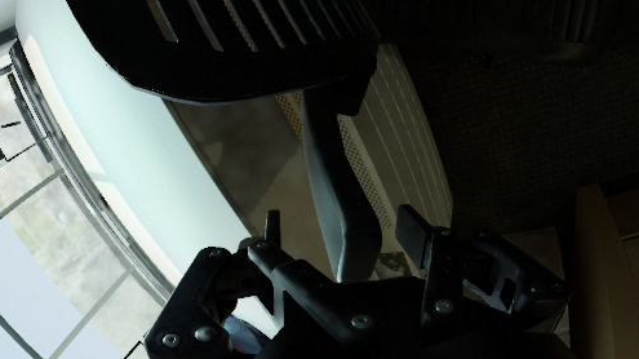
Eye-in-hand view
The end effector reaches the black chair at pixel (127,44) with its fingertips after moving 12.6 cm to the left, 10.5 cm up and 0.8 cm forward.
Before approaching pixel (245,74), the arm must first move 5.7 cm to the left and 8.4 cm up.
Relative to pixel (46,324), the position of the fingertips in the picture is higher.
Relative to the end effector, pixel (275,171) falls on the left.
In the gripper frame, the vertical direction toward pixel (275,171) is down.
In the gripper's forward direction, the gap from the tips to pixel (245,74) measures 4.4 cm.
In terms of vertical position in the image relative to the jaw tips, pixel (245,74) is further up.
